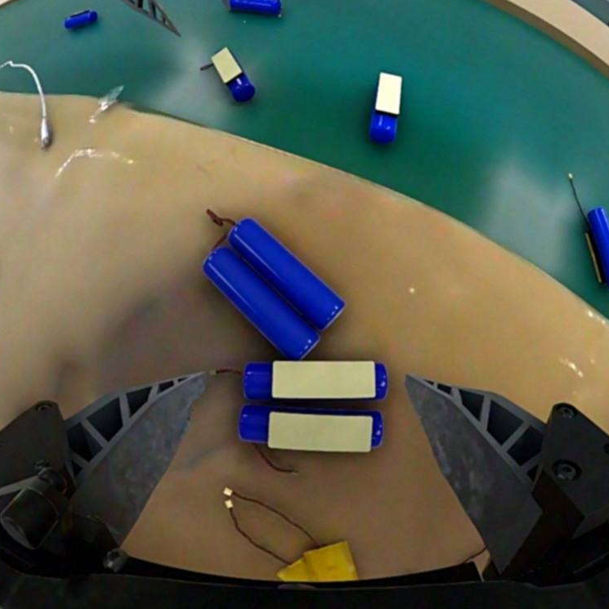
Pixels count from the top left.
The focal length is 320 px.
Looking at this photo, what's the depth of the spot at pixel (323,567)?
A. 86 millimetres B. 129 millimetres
B
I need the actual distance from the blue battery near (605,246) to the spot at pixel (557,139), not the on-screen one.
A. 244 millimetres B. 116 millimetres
B
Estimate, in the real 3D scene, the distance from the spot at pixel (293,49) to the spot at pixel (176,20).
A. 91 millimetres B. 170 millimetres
B
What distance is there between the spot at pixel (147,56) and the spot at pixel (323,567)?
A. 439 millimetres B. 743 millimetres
A
